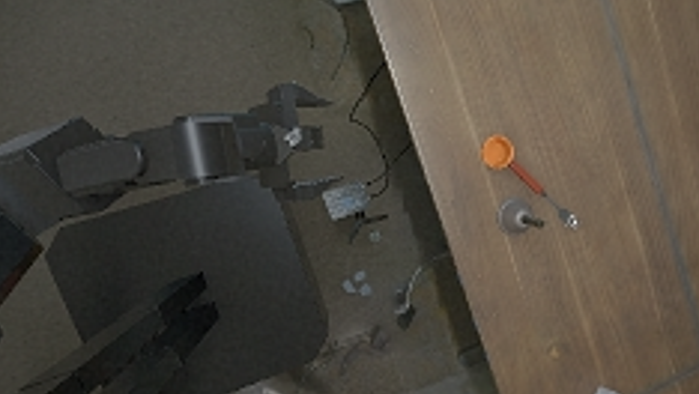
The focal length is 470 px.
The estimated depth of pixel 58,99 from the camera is 1.73 m.
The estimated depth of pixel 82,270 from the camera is 1.51 m.
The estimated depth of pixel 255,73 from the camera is 1.72 m.
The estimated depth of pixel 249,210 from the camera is 1.50 m.
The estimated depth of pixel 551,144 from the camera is 0.87 m.
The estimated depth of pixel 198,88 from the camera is 1.73 m.
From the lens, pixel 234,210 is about 1.50 m away.
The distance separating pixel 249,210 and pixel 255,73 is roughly 0.51 m.
